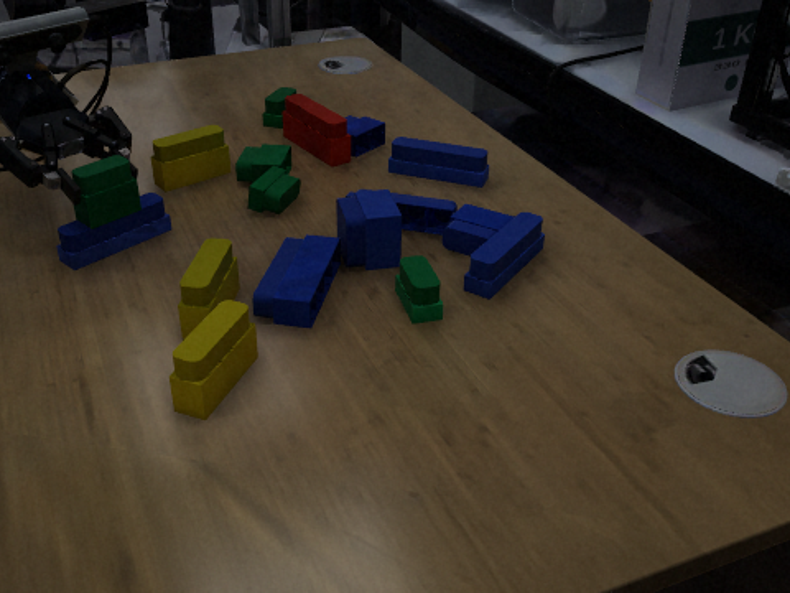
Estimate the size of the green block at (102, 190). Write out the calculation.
Real span ≈ 6.4 cm
Edge pixels: (93, 162), (113, 220)
Span in pixels = √((113 - 93)² + (220 - 162)²) = 61 px
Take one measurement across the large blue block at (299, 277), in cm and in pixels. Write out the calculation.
Real span ≈ 6.7 cm
Edge pixels: (269, 264), (328, 291)
Span in pixels = √((328 - 269)² + (291 - 264)²) = 65 px
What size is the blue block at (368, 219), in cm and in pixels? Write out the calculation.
Real span ≈ 8.6 cm
Edge pixels: (367, 191), (372, 269)
Span in pixels = √((372 - 367)² + (269 - 191)²) = 78 px
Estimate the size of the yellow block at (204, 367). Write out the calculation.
Real span ≈ 10.1 cm
Edge pixels: (172, 406), (248, 315)
Span in pixels = √((248 - 172)² + (406 - 315)²) = 119 px
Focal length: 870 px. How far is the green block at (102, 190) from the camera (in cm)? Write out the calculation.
Distance = focal length × real span / span in pixels = 870 × 6.4 / 61 = 91.3 cm
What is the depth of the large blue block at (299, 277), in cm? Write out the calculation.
Distance = focal length × real span / span in pixels = 870 × 6.7 / 65 = 89.7 cm
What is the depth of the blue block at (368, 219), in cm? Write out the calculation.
Distance = focal length × real span / span in pixels = 870 × 8.6 / 78 = 95.9 cm
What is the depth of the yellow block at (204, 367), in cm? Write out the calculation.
Distance = focal length × real span / span in pixels = 870 × 10.1 / 119 = 73.8 cm
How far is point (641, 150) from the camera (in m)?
1.18
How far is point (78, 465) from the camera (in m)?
0.68
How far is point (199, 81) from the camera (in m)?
1.42
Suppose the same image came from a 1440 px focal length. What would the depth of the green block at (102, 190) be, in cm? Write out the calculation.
Distance = focal length × real span / span in pixels = 1440 × 6.4 / 61 = 151.1 cm
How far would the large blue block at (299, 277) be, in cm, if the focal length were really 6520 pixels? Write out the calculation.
Distance = focal length × real span / span in pixels = 6520 × 6.7 / 65 = 672.1 cm
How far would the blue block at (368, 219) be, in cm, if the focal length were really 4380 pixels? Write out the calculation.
Distance = focal length × real span / span in pixels = 4380 × 8.6 / 78 = 482.9 cm
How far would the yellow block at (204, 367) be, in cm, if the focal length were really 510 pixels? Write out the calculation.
Distance = focal length × real span / span in pixels = 510 × 10.1 / 119 = 43.3 cm
